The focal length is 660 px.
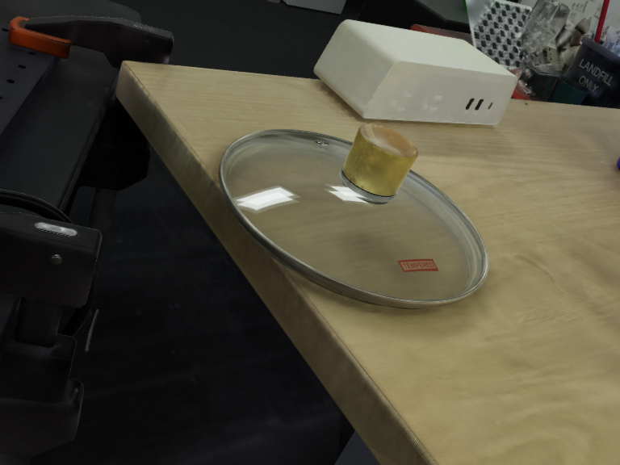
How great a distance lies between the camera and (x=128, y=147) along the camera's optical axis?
1.724 ft

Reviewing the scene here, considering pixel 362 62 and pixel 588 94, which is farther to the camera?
pixel 588 94

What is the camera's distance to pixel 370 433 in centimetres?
29.5

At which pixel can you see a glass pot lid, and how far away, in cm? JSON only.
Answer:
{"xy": [343, 234], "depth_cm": 34.3}

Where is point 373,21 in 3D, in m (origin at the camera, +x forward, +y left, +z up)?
(2.103, -0.201, 0.669)

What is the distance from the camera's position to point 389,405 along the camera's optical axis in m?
0.28

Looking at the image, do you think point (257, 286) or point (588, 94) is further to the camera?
point (588, 94)

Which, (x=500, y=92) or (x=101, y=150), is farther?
(x=500, y=92)

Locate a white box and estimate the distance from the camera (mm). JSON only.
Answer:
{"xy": [476, 85], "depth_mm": 589}

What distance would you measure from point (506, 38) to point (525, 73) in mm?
157

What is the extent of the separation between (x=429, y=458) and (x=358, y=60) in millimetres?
354

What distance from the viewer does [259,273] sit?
35.4 cm

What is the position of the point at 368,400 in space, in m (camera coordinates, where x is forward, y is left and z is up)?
(0.294, -0.026, -0.075)

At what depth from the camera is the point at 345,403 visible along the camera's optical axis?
1.006ft

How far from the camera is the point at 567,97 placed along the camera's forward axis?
4.704 feet

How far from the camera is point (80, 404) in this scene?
32.3cm

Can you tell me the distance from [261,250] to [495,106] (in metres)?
0.37

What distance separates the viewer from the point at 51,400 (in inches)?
12.32

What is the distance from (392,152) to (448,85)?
0.779ft
